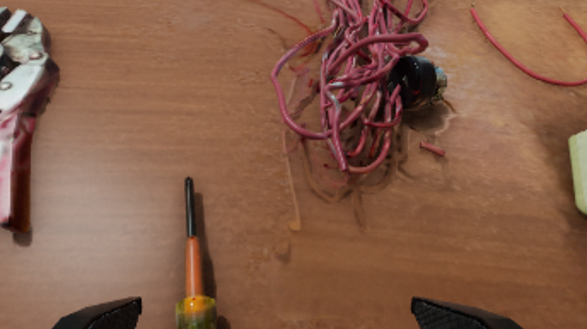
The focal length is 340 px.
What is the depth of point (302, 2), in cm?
30.4
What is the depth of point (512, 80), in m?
0.268
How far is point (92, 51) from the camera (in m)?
0.245
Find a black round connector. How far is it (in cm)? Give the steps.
Location: (420, 94)
Edges: (387, 82), (446, 82)
Size in the image = 446 − 387 = 59 px
Actual size ≈ 3.8 cm
Distance from the camera = focal length × actual size ÷ size in the image = 340 × 3.8 ÷ 59 = 21.9 cm
